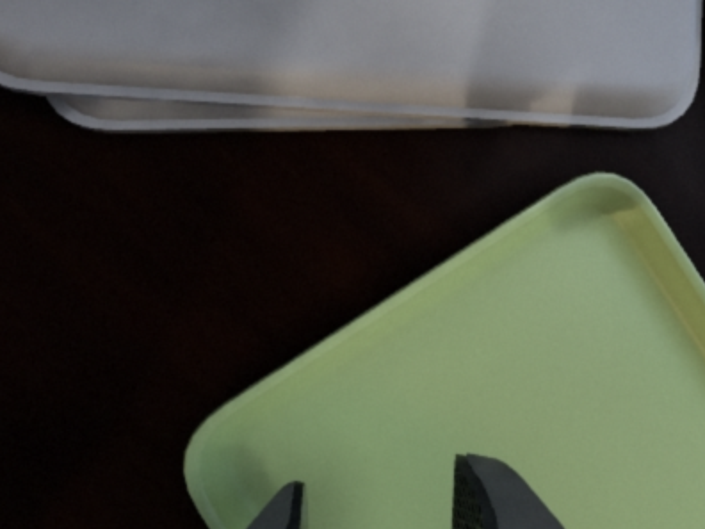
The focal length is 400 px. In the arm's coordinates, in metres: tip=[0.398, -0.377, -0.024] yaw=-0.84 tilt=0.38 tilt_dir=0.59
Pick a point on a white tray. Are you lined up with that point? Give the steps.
White tray: pixel (159, 116)
Spot straight below the gripper: (383, 418)
Error right in the picture ≈ -0.092 m
Error up in the picture ≈ 0.125 m
Picture right, in the arm's axes = (cos(yaw), sin(yaw)) = (cos(-0.84), sin(-0.84)) = (0.667, -0.745)
Picture up, in the arm's axes = (-sin(yaw), cos(yaw)) = (0.745, 0.667)
Move = error right × picture right + error up × picture up = -0.092 × (0.667, -0.745) + 0.125 × (0.745, 0.667) = (0.032, 0.152) m
Target = tip + move = (0.398, -0.377) + (0.032, 0.152) = (0.430, -0.225) m
Distance to move = √(0.032² + 0.152²) = 0.155 m
Lined up (within 0.02 m)? 0.155 ≥ 0.02, so no
